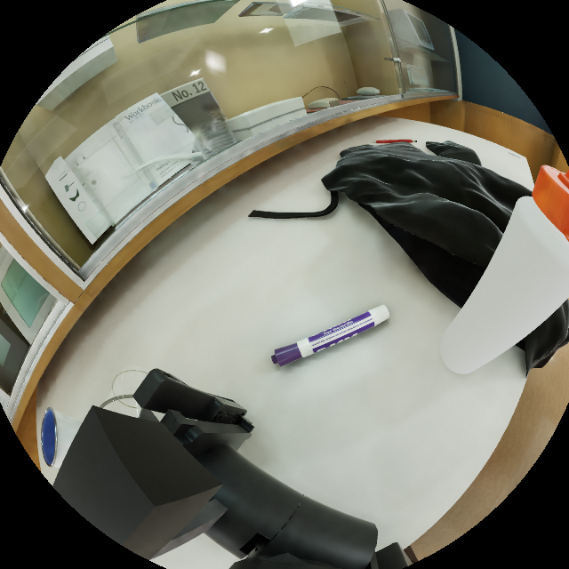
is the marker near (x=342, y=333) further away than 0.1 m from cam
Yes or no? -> Yes
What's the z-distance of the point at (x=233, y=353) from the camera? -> 0.224 m
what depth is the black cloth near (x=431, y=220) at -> 0.164 m
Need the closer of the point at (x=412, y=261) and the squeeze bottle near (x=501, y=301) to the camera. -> The squeeze bottle near (x=501, y=301)
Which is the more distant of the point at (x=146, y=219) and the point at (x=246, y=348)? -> The point at (x=146, y=219)
